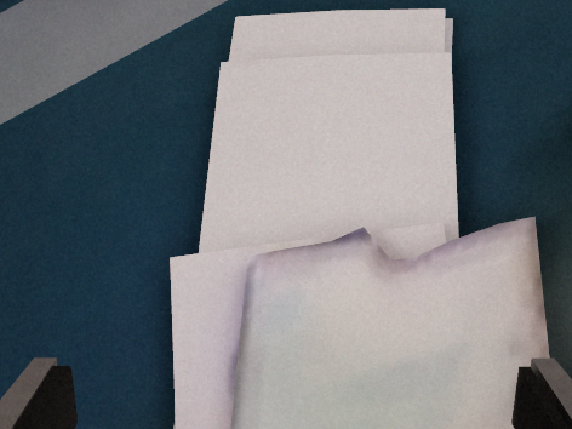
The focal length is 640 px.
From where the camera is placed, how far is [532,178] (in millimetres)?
208

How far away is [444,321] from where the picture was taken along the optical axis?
0.173 m

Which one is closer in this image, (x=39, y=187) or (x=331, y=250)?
(x=331, y=250)

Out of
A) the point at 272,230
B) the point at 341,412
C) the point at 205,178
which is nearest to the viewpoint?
the point at 341,412

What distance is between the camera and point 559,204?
20.3 centimetres

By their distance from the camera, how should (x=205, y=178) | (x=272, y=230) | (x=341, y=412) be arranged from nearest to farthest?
(x=341, y=412)
(x=272, y=230)
(x=205, y=178)

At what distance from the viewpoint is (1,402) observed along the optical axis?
0.103 meters

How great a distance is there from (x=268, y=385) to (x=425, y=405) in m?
0.042

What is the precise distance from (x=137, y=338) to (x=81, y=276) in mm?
31

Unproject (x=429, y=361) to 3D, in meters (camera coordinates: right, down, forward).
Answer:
(0.038, 0.039, 0.170)

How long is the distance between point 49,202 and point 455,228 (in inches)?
5.62

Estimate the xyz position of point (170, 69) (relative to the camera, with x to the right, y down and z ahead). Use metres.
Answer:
(-0.045, -0.056, 0.245)

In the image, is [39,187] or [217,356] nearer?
[217,356]

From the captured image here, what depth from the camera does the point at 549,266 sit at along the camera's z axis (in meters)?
0.197

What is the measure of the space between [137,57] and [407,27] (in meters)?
0.104

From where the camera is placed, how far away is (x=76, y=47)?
0.843ft

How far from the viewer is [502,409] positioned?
0.163m

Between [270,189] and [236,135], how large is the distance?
0.024 meters

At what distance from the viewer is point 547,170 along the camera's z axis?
0.682 ft

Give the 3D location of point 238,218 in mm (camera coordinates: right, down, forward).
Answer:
(-15, 1, 205)

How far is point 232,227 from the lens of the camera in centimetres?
20.4

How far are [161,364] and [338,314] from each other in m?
0.064
